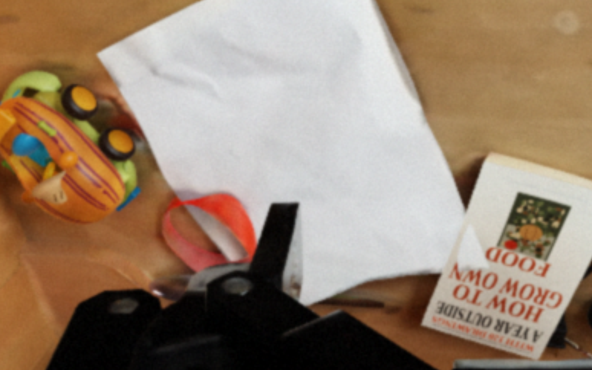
Is it the case that the red band at (230,216) lies farther from the camera than pixel (133,344)? yes
distance from camera to the orange toy car at (101,184)? 19.8 in
Which is nearer in depth, pixel (106,292) or the white paperback book at (545,256)? pixel (106,292)
closer one? pixel (75,346) / pixel (57,155) pixel (75,346)
Please determine how far apart the red band at (230,216) and the orange toy car at (101,184) are. 4.0 in
Tell me the distance between pixel (543,201) and the white paperback book at (545,256). 2.0 in
Which has the larger depth value, pixel (543,201) or pixel (11,320)? pixel (11,320)
Along the viewing direction, how far away is pixel (268,120)? 19.3 in
